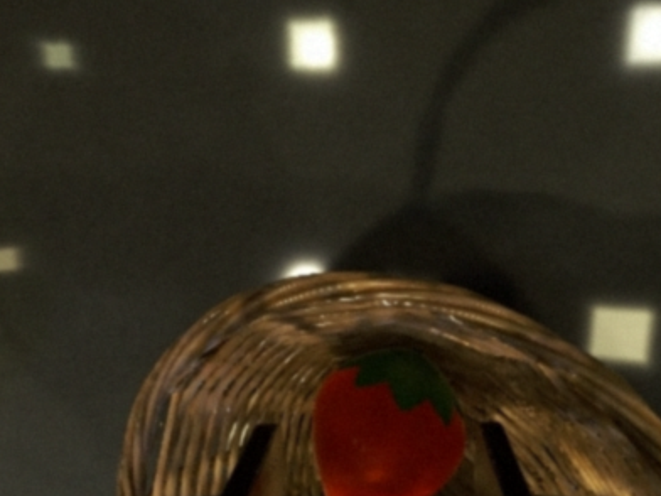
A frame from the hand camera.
Say how far the red toy located at (x=403, y=459) is from the surface at (x=297, y=350). (Unit: centimeters) around 4.2 cm
How much is the distance from the surface at (x=525, y=469) to the surface at (x=358, y=10) (centimeters)? around 15.7 cm
Estimate depth: the red toy located at (x=403, y=459). (Unit: centimeters) around 11.2 cm
Quick sanity check: the surface at (x=297, y=350) more than 26 cm out from the camera? nope
Tell me: the surface at (x=316, y=422) or the surface at (x=241, y=135), which is nearer the camera? the surface at (x=316, y=422)
Length of the straight line joining the surface at (x=316, y=422) and the surface at (x=241, y=135) (centimeters)? around 9.9 cm
What is the direct line distance between the surface at (x=98, y=464) and the surface at (x=557, y=66) (centimeters)? around 24.0 cm
